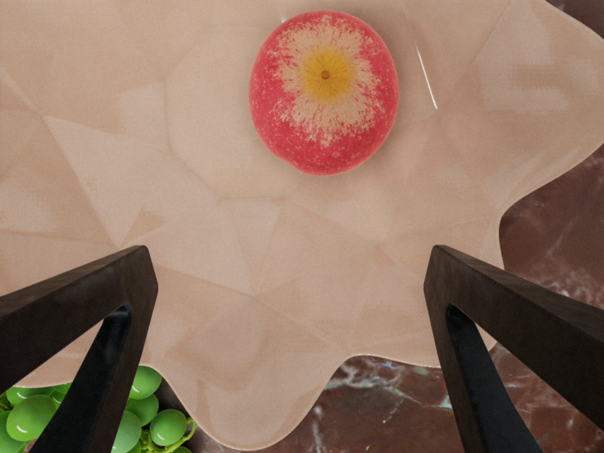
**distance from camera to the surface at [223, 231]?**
17.6 cm

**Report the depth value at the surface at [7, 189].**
13.9 cm

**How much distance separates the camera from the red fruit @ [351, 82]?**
11.7 cm

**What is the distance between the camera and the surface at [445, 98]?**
15.4 cm

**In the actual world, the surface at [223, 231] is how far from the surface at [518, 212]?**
15.9 cm

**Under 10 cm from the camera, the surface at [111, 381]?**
yes

